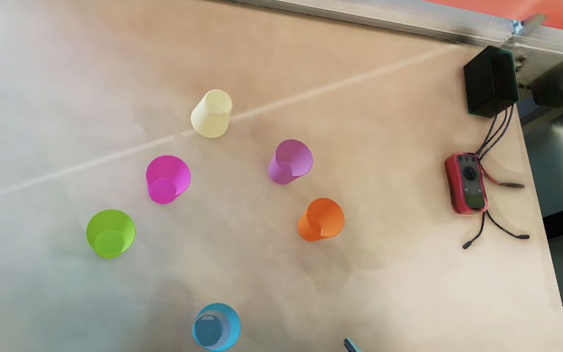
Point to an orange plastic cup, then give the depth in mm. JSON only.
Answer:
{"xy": [322, 215], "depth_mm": 1082}

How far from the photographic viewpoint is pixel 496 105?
1285 mm

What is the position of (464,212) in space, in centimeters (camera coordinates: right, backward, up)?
(40.8, -119.0, -8.1)

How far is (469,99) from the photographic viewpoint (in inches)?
52.50

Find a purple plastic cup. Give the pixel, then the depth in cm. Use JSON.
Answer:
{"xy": [289, 160], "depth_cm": 111.3}

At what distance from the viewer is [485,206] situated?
1192mm

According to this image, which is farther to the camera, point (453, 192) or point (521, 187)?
point (521, 187)

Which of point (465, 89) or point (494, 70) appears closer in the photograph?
point (494, 70)

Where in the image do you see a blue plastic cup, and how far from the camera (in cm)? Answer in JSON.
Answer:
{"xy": [213, 325], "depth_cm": 92.2}

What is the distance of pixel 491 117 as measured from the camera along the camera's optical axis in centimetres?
134.3

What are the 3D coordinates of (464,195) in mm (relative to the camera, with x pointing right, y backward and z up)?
(407, -1187, -43)

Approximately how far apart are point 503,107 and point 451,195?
27.0 cm

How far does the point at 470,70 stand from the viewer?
1.346 meters

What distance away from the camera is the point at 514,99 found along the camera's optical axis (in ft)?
4.132

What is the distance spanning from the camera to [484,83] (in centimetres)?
128.7

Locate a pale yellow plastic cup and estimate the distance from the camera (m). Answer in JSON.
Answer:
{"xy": [216, 119], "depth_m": 1.029}

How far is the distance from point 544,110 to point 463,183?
89.2 cm

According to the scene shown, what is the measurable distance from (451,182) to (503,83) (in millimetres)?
275

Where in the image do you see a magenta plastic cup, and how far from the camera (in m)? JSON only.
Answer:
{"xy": [161, 176], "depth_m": 1.023}

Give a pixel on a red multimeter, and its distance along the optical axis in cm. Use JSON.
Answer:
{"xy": [458, 180], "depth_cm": 119.8}

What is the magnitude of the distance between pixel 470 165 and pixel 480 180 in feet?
0.132

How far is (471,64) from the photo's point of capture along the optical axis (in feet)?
4.419
